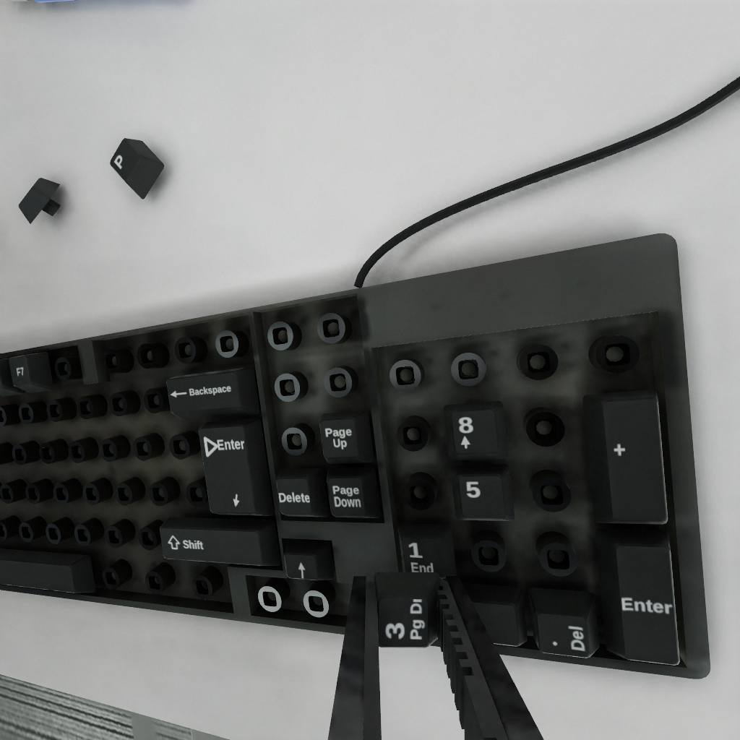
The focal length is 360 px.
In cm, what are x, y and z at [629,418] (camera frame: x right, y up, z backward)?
(7.0, -1.3, -9.6)

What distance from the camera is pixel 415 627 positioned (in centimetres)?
9.3

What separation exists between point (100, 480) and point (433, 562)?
158mm

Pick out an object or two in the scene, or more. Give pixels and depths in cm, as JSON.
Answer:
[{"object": "loose black keycap", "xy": [134, 155], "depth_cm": 14.9}, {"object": "black keyboard cable", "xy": [559, 168], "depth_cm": 10.7}]

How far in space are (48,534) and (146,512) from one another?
5.9 centimetres

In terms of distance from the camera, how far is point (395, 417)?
0.13m

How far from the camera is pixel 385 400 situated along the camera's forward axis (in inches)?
5.02

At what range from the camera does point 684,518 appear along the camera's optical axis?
9.9 cm

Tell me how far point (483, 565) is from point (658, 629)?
0.153 feet

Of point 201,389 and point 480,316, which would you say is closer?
point 480,316

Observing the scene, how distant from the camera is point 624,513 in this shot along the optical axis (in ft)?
0.32

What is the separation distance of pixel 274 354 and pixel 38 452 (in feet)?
0.48

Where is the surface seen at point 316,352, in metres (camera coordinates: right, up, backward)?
(-0.020, 0.007, -0.134)

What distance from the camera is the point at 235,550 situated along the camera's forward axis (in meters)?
0.14

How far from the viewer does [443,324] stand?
0.374ft

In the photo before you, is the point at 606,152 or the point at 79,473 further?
the point at 79,473

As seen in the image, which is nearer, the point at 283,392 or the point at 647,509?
the point at 647,509

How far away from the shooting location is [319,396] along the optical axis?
0.442 feet
